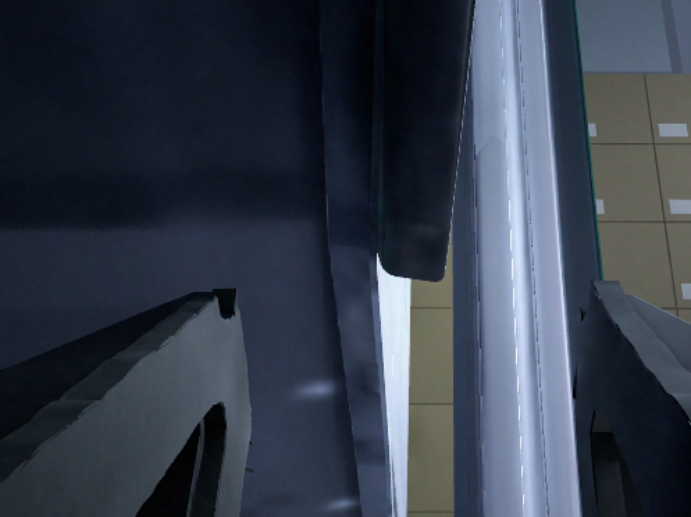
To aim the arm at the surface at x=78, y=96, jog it 3.2 centimeters to the left and 2.2 centimeters up.
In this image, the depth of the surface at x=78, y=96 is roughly 10.0 centimeters.
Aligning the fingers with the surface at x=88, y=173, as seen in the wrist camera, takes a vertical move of 1.2 centimeters up.
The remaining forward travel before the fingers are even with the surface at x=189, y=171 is 1.4 centimeters.
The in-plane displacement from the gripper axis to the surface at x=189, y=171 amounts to 2.3 centimeters to the left and 1.2 centimeters up.
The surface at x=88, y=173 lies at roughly 11.0 centimeters from the camera.
